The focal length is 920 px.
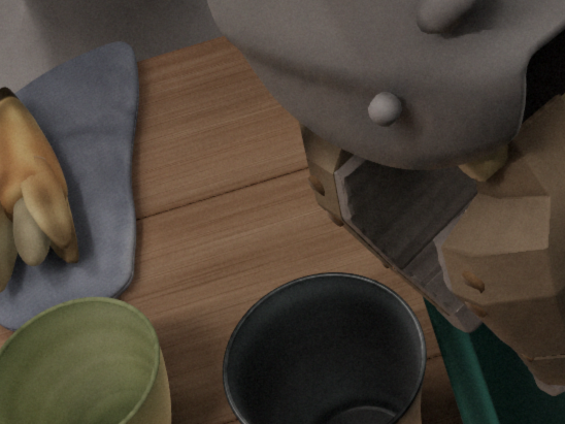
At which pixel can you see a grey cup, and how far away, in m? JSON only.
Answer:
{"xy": [307, 378], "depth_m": 0.408}

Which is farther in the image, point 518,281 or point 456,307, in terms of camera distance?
point 456,307

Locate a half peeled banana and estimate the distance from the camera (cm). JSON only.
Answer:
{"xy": [27, 212], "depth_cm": 53.0}

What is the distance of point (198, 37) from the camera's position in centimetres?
91.0

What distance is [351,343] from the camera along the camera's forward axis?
398 millimetres

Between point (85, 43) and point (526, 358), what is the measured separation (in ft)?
2.372

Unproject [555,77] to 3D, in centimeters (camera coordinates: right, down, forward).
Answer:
(6.0, -3.0, 20.0)

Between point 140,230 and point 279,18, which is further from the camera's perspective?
point 140,230

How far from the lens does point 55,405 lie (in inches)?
18.05

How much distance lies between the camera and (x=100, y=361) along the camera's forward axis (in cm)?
46.5

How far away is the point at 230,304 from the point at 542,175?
31.7 cm

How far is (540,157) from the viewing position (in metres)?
0.198

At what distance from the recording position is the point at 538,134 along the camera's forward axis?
0.198 m

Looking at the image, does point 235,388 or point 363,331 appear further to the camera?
point 363,331

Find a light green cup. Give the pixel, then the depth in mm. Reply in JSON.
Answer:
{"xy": [109, 365], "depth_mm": 467}

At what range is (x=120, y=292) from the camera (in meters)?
0.518

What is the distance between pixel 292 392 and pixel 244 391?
0.044m

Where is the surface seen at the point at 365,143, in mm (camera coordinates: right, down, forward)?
(18, -15, 202)

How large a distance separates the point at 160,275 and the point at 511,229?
342mm

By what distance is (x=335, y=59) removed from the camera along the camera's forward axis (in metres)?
0.179
